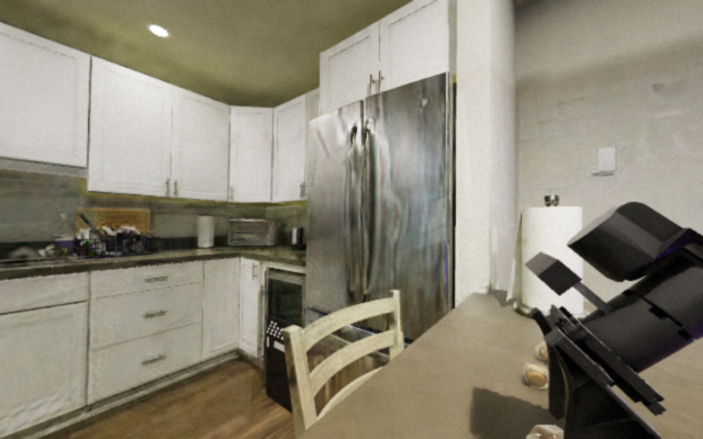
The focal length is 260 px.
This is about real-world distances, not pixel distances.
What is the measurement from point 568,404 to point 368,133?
3.687 ft

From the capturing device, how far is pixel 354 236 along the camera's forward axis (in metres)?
1.285

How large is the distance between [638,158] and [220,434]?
100.12 inches

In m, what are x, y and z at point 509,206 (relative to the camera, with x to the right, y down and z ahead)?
(0.808, -0.065, 1.341)

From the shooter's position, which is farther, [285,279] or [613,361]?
[285,279]

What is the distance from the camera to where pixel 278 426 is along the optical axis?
1.508m

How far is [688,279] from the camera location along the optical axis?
231 mm

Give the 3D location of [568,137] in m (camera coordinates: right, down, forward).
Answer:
(1.139, -0.430, 1.374)

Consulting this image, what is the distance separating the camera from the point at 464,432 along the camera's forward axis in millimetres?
320

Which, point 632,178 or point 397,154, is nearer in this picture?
point 397,154

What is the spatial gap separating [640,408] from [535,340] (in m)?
0.215

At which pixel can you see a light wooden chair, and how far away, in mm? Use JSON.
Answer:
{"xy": [299, 376], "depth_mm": 512}

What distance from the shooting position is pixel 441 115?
1.048m

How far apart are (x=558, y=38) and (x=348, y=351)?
6.157 feet

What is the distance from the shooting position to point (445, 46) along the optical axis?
1.176 meters

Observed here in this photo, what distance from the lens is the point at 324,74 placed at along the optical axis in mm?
1648

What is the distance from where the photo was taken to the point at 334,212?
4.526ft
